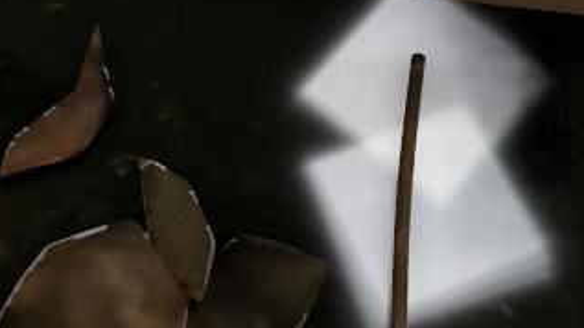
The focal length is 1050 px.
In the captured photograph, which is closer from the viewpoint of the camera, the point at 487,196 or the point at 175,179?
the point at 175,179

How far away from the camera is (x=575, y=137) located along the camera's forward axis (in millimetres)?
318

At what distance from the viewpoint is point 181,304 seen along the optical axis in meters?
0.261

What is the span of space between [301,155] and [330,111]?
0.018 meters

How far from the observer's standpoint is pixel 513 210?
0.305 m

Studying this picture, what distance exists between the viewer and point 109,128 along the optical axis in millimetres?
298

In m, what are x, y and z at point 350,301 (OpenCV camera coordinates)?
(0.016, 0.037, 0.286)

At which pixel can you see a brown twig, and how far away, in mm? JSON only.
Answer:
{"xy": [398, 262], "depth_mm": 288}

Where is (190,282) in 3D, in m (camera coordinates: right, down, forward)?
(-0.025, 0.030, 0.262)

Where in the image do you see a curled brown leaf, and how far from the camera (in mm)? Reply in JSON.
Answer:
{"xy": [69, 137], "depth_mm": 288}

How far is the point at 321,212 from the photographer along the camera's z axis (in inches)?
11.64

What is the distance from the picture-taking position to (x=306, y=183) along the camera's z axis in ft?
0.981

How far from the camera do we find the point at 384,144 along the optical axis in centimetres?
30.8

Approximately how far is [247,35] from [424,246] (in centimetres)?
8.2

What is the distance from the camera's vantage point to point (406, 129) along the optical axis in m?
0.307

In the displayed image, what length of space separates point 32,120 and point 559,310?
156mm

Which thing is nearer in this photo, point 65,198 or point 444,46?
point 65,198

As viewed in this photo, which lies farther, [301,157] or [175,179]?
[301,157]

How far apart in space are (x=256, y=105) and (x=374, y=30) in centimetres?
4.6
